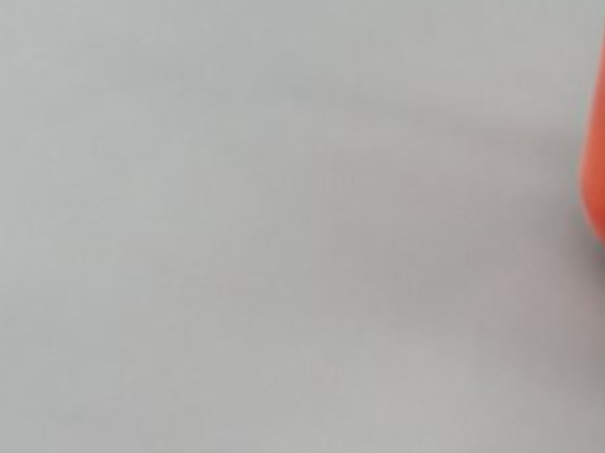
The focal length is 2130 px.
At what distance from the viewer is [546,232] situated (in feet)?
1.057

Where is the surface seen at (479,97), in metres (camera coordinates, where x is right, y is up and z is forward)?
(0.030, 0.022, 0.357)

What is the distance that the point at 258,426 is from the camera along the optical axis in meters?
0.282

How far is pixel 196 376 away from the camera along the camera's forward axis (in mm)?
291

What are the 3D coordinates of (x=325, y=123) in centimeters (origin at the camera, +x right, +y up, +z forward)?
(0.4, 1.7, 35.0)

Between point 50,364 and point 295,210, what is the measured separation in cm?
5.2

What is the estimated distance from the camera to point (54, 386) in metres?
0.289

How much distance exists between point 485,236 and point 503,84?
0.048 meters

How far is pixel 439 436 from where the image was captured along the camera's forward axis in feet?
0.920

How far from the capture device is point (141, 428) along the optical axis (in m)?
0.282

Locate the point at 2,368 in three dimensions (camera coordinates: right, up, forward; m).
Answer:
(-0.041, -0.020, 0.293)

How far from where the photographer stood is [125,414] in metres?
0.284

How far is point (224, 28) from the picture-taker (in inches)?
14.87

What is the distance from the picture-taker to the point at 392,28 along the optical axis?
378mm

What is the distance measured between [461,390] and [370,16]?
11.1cm

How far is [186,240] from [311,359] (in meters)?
0.035
